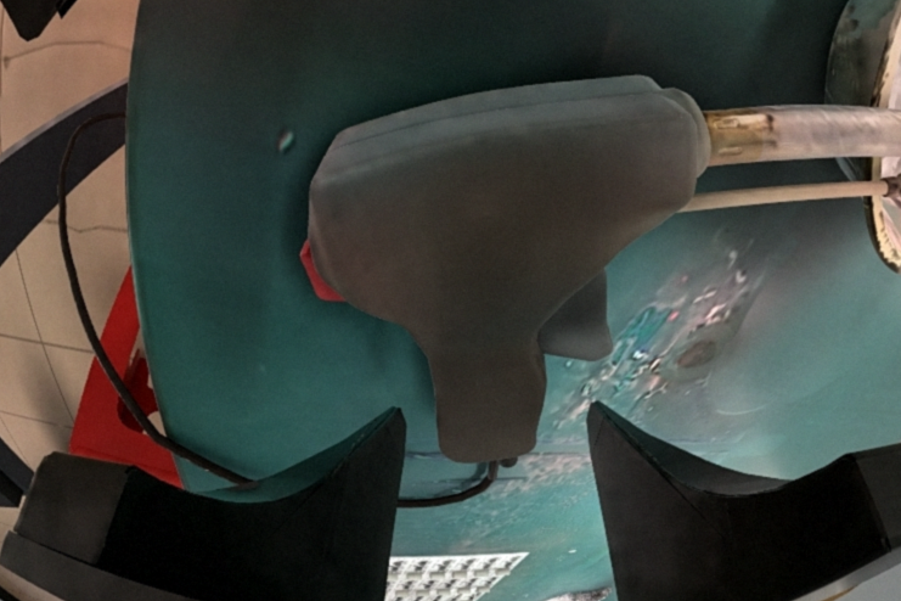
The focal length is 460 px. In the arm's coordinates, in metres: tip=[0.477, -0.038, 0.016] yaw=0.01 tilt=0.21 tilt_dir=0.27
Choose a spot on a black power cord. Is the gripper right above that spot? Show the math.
Black power cord: pixel (62, 200)
Going straight down, the gripper lands at: (480, 352)
Gap right in the image: about -0.205 m
Gap up in the image: about 0.065 m
Image right, in the arm's axes = (cos(yaw), sin(yaw)) = (cos(0.01), sin(0.01)) = (1.000, 0.010)
Image up, in the arm's axes = (-sin(yaw), cos(yaw)) = (-0.010, 1.000)
Move = gap right * image right + gap up * image up = -0.205 * (1.000, 0.010) + 0.065 * (-0.010, 1.000) = (-0.206, 0.063) m
Target = tip + move = (0.477, -0.038) + (-0.206, 0.063) = (0.271, 0.025) m
Length of the move = sqrt((-0.206)^2 + 0.063^2) = 0.215 m
Lined up (within 0.02 m)? 0.215 >= 0.02, so no
